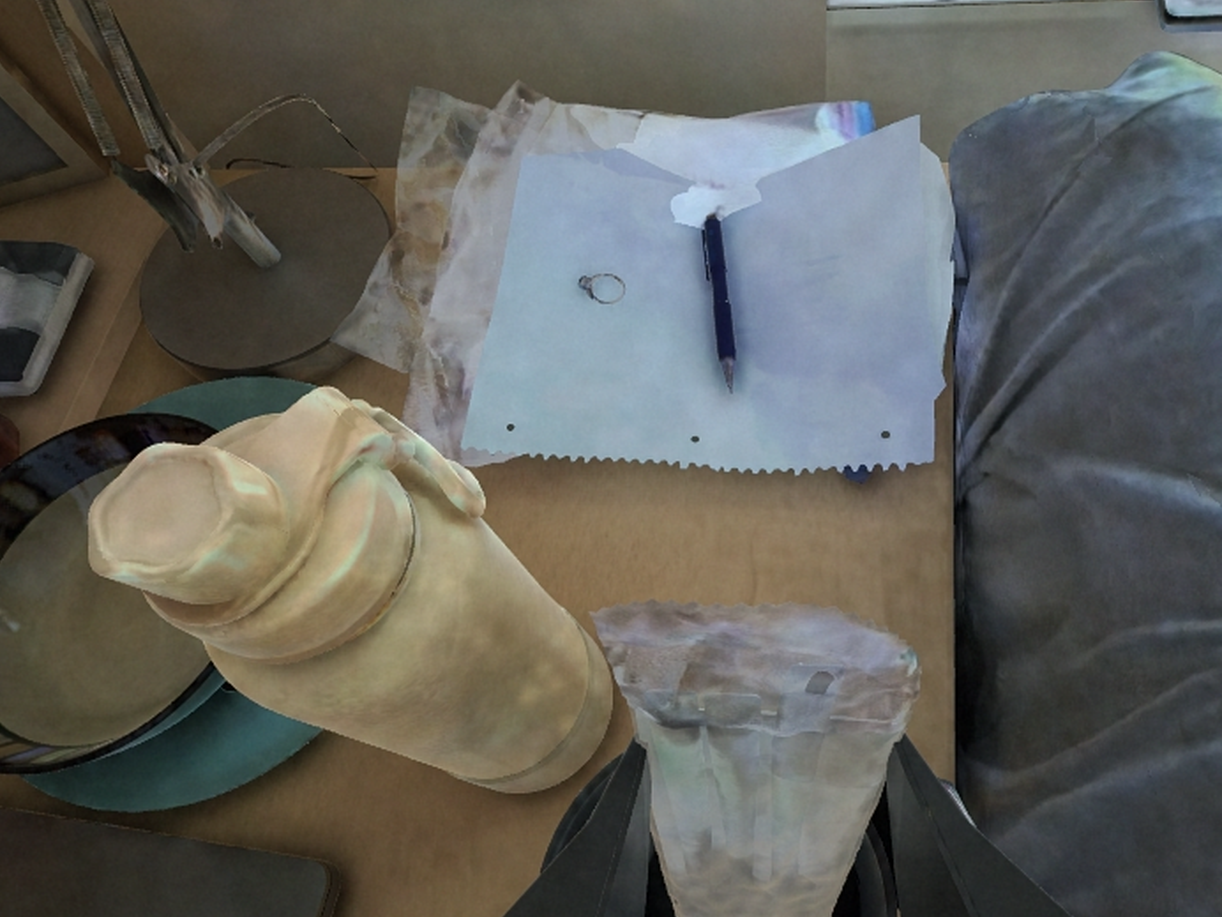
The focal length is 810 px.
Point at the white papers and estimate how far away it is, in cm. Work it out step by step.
Location: (652, 391)
Opposite edges: (501, 269), (951, 304)
Apparent span = sqrt((951 - 501)^2 + (304 - 269)^2) = 451 px
Real span ≈ 27.6 cm
Distance from the camera = focal length * real span / apparent span = 810 * 27.6 / 451 = 49.6 cm
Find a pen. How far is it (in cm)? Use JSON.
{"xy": [719, 317], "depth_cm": 48.9}
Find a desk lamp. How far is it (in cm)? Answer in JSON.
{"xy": [232, 274], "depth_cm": 54.9}
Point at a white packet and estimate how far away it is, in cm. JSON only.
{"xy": [792, 721], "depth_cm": 14.0}
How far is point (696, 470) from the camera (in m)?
0.487
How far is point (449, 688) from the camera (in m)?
0.269
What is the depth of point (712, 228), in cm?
52.0
